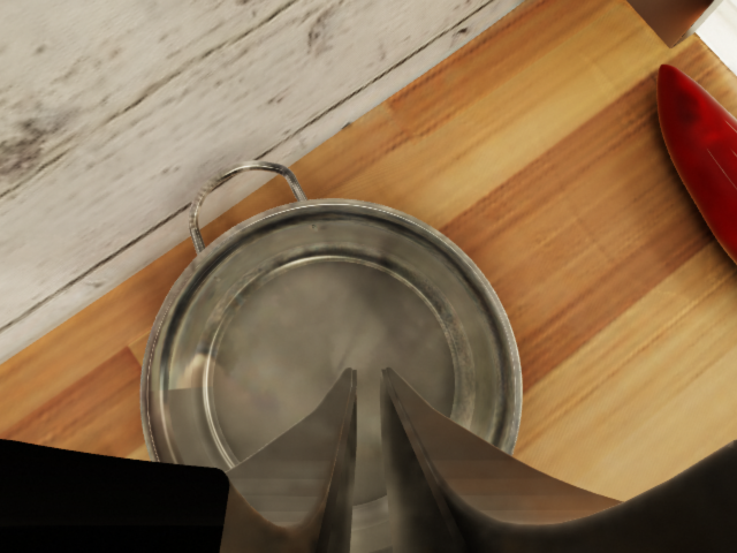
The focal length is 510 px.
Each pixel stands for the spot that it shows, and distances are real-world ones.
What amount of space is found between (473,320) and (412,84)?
3.56 inches

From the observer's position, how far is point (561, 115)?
7.27 inches

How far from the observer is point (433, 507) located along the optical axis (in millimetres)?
55

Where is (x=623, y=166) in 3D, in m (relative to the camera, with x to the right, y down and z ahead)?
(0.090, -0.039, 0.182)

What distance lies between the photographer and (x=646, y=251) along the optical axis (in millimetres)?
177

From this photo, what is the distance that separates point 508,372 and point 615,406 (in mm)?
53

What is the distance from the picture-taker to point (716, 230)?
0.168 metres

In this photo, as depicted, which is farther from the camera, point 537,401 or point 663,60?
point 663,60

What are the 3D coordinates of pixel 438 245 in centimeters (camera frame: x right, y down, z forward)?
(2.0, -0.9, 14.3)

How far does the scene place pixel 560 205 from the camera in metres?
0.178

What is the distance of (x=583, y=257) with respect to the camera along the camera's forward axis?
17.5cm

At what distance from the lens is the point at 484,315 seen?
0.143 metres

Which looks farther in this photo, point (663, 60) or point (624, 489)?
point (663, 60)

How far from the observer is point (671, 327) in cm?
17.2

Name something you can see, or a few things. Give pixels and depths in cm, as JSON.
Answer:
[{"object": "red pepper", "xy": [698, 137], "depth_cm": 16.5}]

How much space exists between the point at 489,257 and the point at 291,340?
0.072 metres

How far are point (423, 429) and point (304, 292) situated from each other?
3.79 inches
